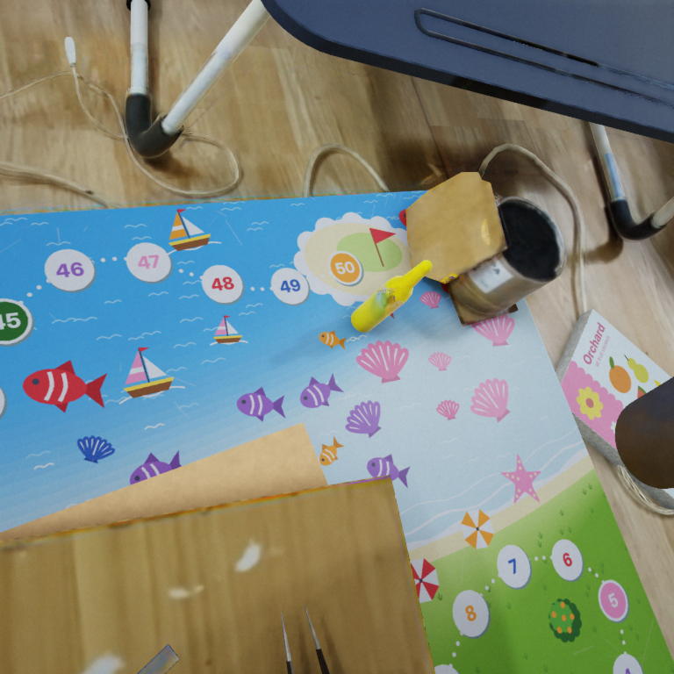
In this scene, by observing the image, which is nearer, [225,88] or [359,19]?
[359,19]

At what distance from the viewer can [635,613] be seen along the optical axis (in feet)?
1.154

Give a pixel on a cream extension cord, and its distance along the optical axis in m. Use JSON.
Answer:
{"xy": [583, 240], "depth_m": 0.898}

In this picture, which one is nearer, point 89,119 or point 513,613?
point 513,613

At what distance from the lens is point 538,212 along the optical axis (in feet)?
1.207

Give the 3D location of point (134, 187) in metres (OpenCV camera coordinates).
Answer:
(-0.197, -0.146, 0.650)

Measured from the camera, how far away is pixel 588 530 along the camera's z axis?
35.9 cm

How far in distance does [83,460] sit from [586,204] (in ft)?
2.785

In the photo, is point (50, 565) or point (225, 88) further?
point (225, 88)

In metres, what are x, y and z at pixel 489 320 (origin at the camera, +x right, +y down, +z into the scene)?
(0.088, -0.009, 0.384)

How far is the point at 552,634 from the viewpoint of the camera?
0.326 metres

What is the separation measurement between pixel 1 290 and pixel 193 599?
0.587 feet

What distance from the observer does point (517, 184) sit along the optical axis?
894mm

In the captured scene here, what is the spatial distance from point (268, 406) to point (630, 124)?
0.451 metres

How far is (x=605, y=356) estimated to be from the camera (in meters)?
0.809

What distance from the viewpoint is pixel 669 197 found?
3.401 feet

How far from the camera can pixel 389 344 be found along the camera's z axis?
349 mm

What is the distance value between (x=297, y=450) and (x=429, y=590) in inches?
5.99
